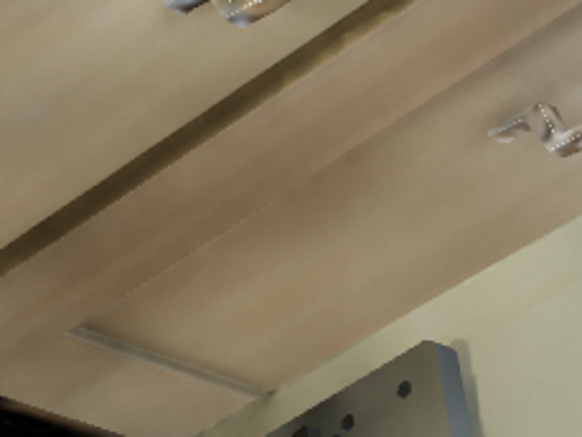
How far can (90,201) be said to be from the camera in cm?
161.7

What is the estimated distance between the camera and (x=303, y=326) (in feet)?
5.686

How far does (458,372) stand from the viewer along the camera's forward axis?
1.250 m

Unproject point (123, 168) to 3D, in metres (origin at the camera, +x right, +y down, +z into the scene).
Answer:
(-0.068, -0.020, 1.607)

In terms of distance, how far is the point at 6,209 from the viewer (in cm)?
159.7

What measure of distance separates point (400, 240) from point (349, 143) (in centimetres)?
9.9

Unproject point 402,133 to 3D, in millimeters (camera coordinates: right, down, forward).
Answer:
(45, -34, 1604)

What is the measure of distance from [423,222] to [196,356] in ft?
0.448

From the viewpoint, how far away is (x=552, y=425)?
122.3cm

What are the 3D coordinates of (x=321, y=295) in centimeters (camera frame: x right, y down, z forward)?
(1.3, 3.3, 171.2)

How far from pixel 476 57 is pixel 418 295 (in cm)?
20.2

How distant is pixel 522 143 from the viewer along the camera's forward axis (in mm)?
1624

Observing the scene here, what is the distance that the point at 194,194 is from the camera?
1.609m

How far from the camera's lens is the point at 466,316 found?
126.4cm

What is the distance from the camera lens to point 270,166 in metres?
1.598

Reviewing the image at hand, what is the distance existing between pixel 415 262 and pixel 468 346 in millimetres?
439
